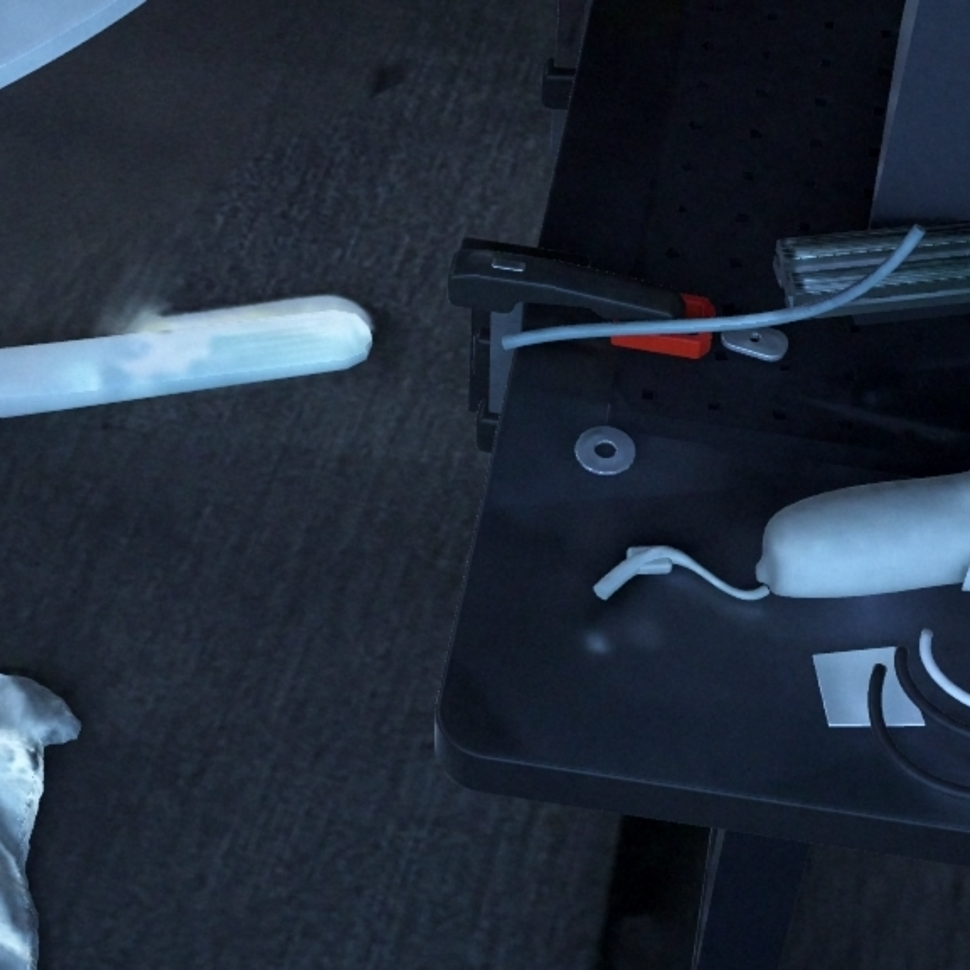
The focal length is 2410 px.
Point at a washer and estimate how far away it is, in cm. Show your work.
Pixel: (603, 433)
Endpoints: (575, 450), (634, 450)
Apparent span = 634 - 575 = 59 px
Actual span ≈ 2.2 cm
Distance = focal length * actual span / apparent span = 2410 * 2.2 / 59 = 89.9 cm
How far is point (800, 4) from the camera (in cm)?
107.1
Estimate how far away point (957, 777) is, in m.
0.840
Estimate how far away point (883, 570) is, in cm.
86.2
